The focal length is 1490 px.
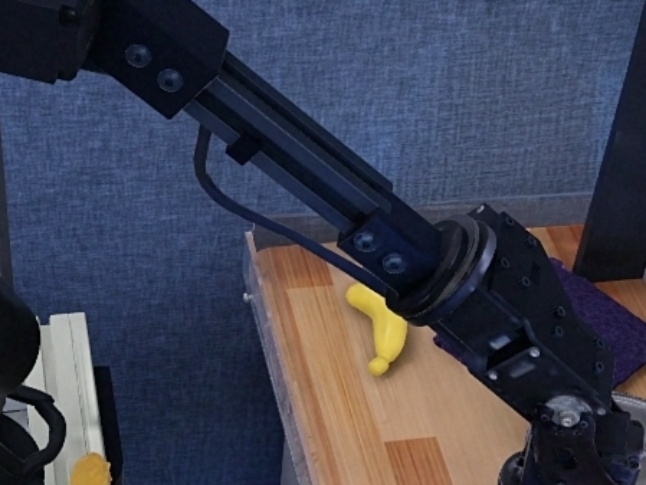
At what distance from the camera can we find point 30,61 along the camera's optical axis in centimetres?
48.0

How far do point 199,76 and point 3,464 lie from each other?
25.6cm

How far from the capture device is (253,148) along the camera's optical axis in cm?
53.7

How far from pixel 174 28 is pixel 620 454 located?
255 mm

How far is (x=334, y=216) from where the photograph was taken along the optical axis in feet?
1.824

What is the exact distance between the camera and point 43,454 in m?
0.698

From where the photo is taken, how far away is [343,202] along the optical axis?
0.559 metres

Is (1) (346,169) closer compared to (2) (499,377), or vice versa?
(1) (346,169)

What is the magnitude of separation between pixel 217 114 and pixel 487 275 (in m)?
0.121

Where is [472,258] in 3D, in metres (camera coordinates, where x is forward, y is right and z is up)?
(0.557, 0.056, -0.006)

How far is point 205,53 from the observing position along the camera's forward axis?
20.32 inches

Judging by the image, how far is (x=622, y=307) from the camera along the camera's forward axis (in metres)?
0.950

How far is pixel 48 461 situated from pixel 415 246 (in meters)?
0.242

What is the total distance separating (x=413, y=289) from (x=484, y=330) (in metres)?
0.036

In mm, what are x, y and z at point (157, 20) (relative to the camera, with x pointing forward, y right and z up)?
(507, -56, 75)

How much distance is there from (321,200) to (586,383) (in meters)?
0.128

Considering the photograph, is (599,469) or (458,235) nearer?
(458,235)

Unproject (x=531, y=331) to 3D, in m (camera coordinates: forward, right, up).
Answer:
(0.569, 0.080, -0.034)

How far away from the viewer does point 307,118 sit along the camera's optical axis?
1.803ft

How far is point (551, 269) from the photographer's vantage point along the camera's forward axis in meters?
0.599
